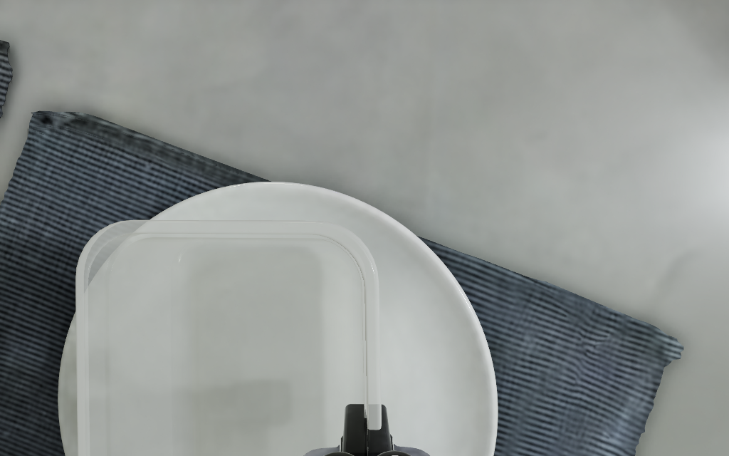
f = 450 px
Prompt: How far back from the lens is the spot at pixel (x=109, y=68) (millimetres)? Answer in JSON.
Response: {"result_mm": 230}

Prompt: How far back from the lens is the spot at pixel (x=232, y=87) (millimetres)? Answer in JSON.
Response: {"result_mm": 225}

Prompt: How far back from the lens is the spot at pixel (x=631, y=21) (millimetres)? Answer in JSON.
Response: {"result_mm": 210}

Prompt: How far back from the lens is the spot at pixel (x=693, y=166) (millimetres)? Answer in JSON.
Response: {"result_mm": 208}

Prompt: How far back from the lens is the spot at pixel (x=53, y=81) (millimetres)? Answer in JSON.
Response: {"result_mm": 232}

